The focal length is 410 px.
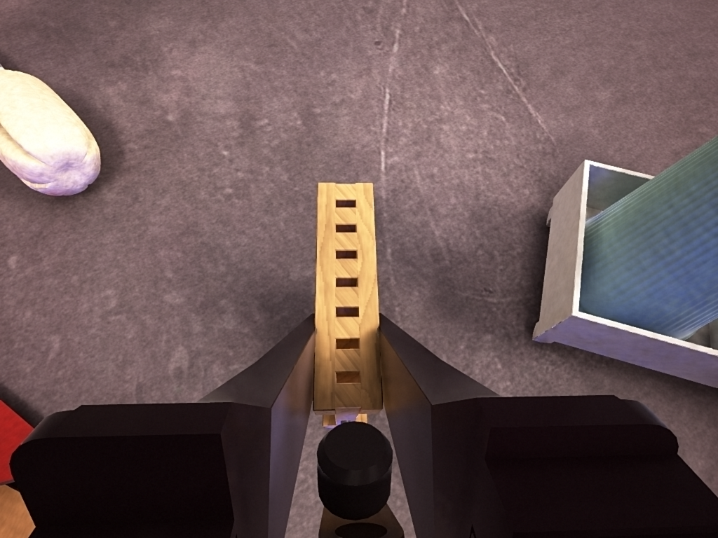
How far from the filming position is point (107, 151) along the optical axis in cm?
29.9

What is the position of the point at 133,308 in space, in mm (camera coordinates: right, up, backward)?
(-139, -24, -250)

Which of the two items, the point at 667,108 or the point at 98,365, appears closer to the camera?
the point at 98,365

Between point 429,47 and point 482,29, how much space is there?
5.6 cm

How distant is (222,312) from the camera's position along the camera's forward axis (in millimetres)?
250

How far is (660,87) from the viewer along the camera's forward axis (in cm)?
34.2

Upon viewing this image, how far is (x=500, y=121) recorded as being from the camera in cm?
32.1

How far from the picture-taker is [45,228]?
0.890ft

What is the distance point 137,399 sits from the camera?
228 mm

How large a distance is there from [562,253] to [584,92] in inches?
7.55

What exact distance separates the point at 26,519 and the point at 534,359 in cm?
27.2

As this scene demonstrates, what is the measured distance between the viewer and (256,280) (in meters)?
0.26

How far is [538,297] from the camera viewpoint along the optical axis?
260mm

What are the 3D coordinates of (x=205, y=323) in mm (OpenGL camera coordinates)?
(-93, -33, -247)

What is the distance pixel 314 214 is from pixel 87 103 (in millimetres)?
207

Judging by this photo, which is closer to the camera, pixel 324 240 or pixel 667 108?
pixel 324 240

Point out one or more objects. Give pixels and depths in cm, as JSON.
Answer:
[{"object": "rack", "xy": [348, 211], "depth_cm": 14.1}, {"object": "brush", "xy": [59, 158], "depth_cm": 23.9}]

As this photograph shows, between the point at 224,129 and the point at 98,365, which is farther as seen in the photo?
the point at 224,129
